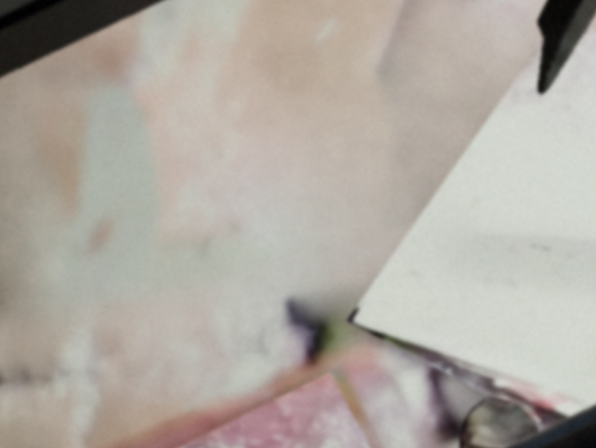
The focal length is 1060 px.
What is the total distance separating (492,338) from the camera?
0.54m

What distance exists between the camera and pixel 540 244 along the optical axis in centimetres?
54.8

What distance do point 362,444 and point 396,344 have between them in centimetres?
5.5

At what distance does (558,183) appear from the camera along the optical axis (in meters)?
0.55

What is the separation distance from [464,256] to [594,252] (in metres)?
0.06

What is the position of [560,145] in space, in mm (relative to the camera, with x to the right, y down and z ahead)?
(136, -41, 559)

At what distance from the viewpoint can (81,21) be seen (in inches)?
22.18

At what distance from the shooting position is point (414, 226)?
1.847 feet

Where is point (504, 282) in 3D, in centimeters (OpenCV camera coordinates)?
(10.5, 3.0, 54.6)

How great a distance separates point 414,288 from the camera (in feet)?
1.82

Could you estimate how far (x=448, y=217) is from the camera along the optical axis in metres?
0.56

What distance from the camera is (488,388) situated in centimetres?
53.3

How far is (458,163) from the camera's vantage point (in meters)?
0.57

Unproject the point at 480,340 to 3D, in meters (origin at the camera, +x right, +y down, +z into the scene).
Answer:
(0.092, 0.059, 0.540)
